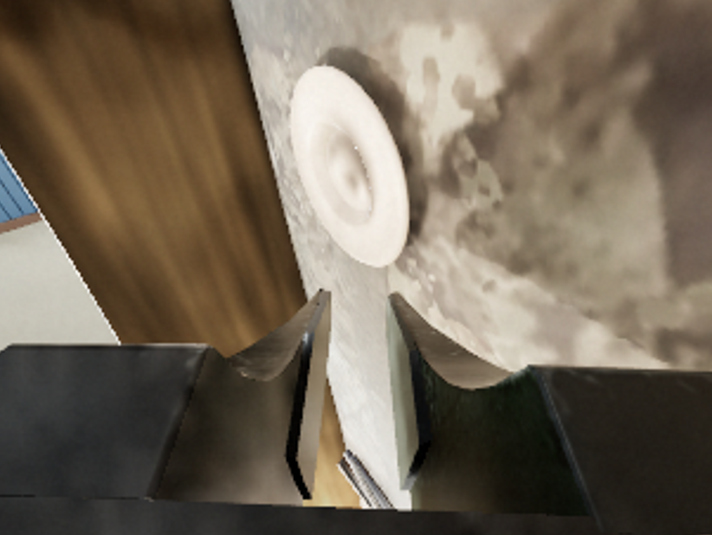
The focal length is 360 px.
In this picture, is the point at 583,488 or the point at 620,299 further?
the point at 620,299

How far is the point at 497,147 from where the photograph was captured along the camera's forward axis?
11.0 centimetres

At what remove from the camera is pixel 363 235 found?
0.613ft

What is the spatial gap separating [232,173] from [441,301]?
190mm

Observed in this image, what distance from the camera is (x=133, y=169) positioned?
23.4 cm

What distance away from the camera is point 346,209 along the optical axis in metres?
0.200

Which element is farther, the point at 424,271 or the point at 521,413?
the point at 424,271

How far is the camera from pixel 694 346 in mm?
93

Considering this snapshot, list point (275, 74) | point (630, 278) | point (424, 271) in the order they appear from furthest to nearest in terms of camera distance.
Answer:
point (275, 74) > point (424, 271) > point (630, 278)

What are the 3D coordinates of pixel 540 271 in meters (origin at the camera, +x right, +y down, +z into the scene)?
(0.060, -0.001, 0.120)

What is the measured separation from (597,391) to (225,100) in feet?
0.896

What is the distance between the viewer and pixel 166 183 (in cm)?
25.1

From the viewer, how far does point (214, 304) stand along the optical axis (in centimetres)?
32.1

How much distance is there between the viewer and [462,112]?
11.5cm

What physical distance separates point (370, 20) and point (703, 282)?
129 millimetres

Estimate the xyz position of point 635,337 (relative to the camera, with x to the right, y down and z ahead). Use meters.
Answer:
(0.077, 0.018, 0.105)

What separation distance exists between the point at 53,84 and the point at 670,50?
0.271m

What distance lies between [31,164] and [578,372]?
281 mm

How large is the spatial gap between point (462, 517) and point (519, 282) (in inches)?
4.52

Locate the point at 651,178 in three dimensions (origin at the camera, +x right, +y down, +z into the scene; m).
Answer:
(0.067, -0.021, 0.082)

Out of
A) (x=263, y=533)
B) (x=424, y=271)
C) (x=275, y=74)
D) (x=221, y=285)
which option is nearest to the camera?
(x=263, y=533)

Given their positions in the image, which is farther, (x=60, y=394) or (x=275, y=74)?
(x=275, y=74)

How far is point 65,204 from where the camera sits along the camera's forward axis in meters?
0.224
